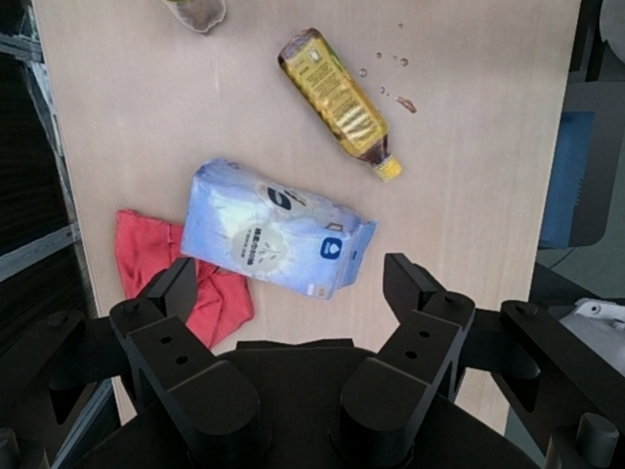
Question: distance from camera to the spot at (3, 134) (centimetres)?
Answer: 68.6cm

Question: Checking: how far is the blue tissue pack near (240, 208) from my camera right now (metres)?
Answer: 0.382m

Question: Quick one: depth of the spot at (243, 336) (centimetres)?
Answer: 53.8cm

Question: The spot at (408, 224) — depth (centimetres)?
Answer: 49.6cm

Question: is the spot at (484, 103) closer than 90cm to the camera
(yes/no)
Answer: Yes

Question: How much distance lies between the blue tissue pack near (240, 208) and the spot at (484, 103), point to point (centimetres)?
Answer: 36.0cm

